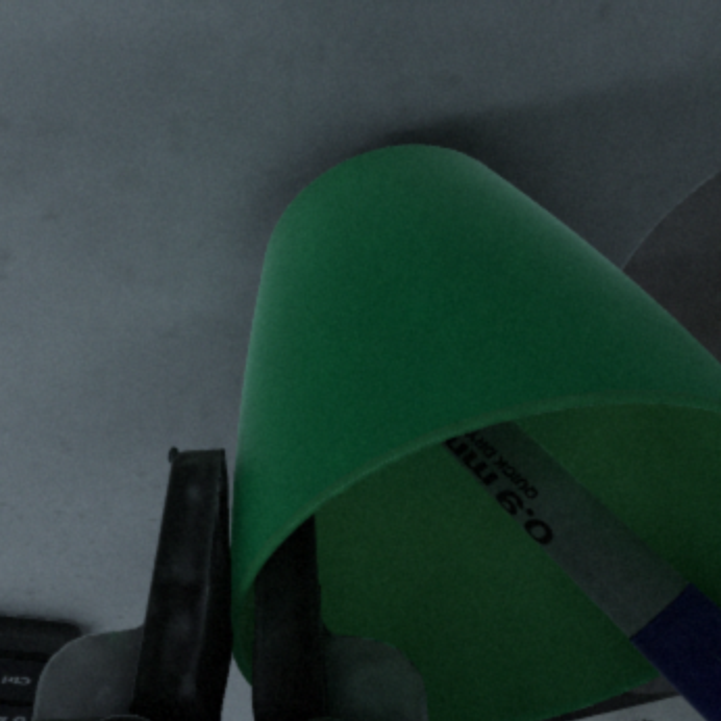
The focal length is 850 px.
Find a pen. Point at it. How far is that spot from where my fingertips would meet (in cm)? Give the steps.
Where the fingertips would meet: pixel (246, 500), depth ≈ 12.5 cm
Pen: pixel (515, 459), depth ≈ 13.1 cm
Forward = object depth - fingertip depth = 13.1 - 12.5 = 0.6 cm
Right of the fingertips ≈ 4.1 cm
Down from the fingertips ≈ -0.6 cm
Distance = √(forward² + right² + down²) = √(0.6² + 4.1² + (-0.6)²) = 4.2 cm
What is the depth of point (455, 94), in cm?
15.4
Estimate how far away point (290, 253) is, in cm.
13.7
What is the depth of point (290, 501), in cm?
9.6
